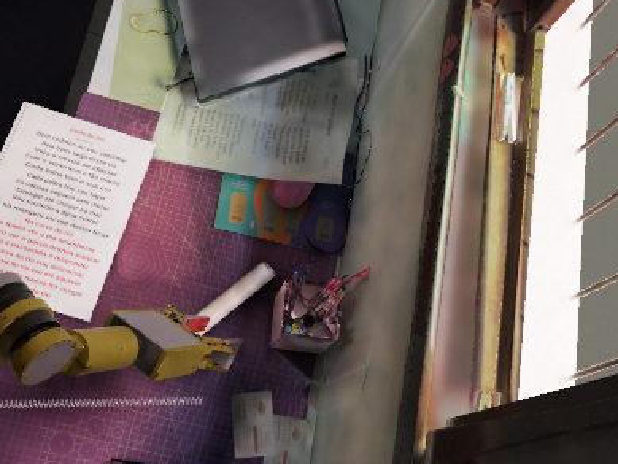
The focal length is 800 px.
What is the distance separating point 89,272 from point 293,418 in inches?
14.41

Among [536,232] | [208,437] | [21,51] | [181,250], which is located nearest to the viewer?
[536,232]

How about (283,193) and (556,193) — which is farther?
(283,193)

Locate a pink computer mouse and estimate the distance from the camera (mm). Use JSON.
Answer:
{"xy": [291, 191], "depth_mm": 1255}

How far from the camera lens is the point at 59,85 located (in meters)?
2.045

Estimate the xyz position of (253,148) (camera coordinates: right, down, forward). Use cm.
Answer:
(-8.8, -13.2, 127.2)

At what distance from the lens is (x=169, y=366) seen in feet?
3.064

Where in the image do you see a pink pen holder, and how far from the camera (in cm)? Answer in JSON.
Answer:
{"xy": [331, 334], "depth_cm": 112.9}

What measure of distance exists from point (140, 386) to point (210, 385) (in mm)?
99

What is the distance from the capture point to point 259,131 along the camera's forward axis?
1.288 m

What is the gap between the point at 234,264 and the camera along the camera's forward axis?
1.229 metres

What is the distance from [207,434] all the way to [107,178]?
1.353 ft

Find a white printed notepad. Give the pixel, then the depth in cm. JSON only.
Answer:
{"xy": [24, 229], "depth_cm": 117.3}

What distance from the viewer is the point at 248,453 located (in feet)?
3.736

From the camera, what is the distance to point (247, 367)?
1181mm

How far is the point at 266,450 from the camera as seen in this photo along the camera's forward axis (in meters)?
1.146

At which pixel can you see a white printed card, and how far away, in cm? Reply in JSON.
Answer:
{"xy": [259, 415], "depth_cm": 116.0}

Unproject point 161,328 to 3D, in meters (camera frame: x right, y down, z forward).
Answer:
(-0.180, 0.117, 0.974)

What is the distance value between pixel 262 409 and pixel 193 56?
559 millimetres

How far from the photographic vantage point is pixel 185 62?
4.347 feet

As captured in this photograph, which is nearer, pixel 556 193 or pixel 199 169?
pixel 556 193
